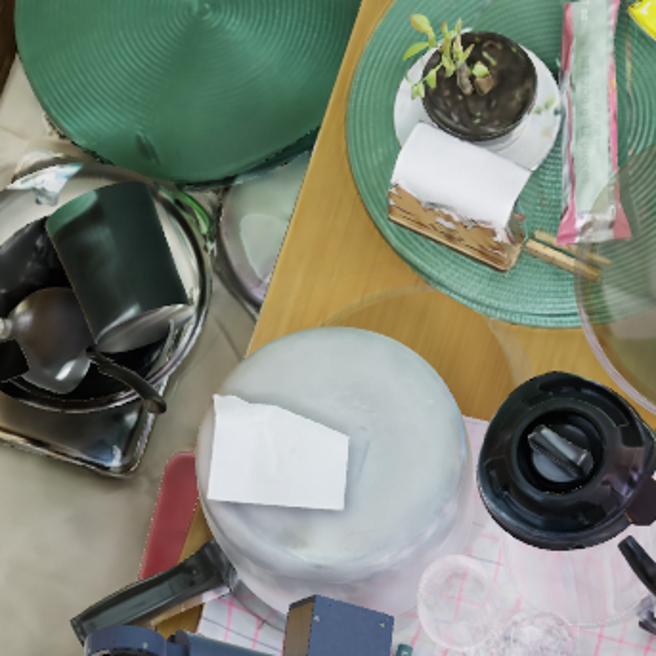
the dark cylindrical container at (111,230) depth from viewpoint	3.61 meters
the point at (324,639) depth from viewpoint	3.05 meters
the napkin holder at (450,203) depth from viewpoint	3.40 meters
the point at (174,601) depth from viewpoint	3.31 meters
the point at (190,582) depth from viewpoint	3.31 meters
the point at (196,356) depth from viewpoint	3.75 meters
